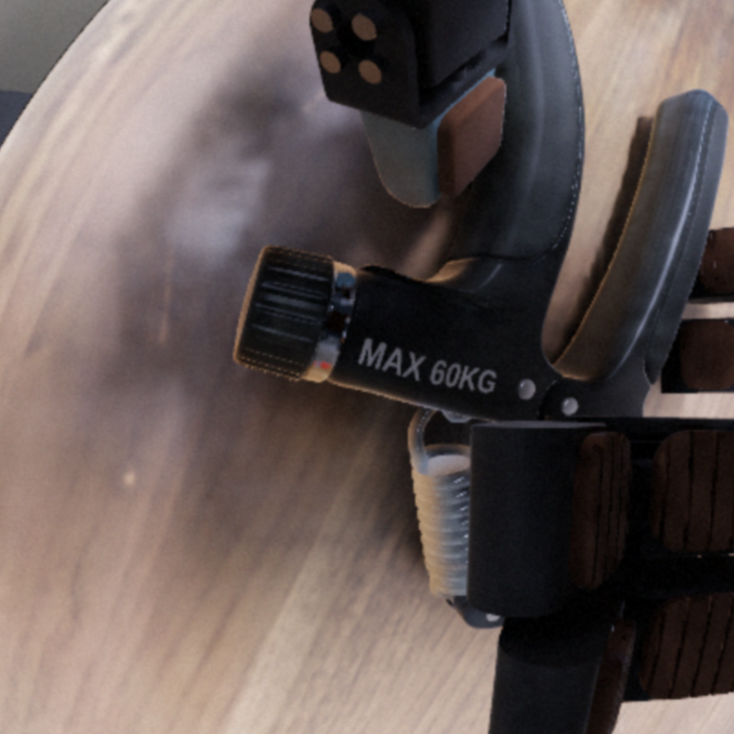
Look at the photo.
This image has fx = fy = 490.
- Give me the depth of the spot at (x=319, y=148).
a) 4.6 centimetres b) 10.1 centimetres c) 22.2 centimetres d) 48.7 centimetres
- b
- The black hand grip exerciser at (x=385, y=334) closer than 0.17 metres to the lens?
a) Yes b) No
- a
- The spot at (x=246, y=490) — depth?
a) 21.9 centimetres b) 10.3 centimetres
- b
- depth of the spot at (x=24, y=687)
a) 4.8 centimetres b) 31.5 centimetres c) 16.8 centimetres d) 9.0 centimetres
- d
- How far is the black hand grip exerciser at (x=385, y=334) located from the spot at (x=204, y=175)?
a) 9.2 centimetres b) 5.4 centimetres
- b
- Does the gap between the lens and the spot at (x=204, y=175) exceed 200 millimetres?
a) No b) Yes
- a
